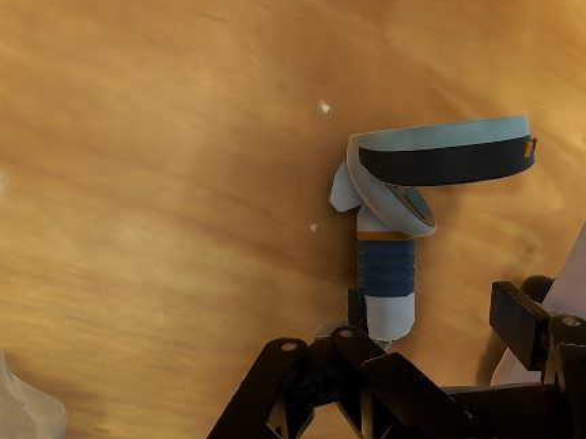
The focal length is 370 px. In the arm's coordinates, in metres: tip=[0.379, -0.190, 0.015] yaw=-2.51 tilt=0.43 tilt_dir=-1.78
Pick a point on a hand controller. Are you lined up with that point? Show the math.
Hand controller: at (366, 180)
Where the gripper would land: (389, 292)
Offset right in the image: about -0.019 m
Offset up in the image: about 0.059 m
Image right, in the arm's axes = (cos(yaw), sin(yaw)) = (cos(-2.51), sin(-2.51)) = (-0.807, -0.590)
Image up, in the arm's axes = (-sin(yaw), cos(yaw)) = (0.590, -0.807)
Move = offset right * image right + offset up * image up = -0.019 * (-0.807, -0.590) + 0.059 * (0.590, -0.807) = (0.050, -0.036) m
New position = tip + move = (0.379, -0.190) + (0.050, -0.036) = (0.429, -0.226) m
Distance to move = sqrt(0.050^2 + (-0.036)^2) = 0.062 m
Lined up (within 0.02 m)? 0.062 >= 0.02, so no
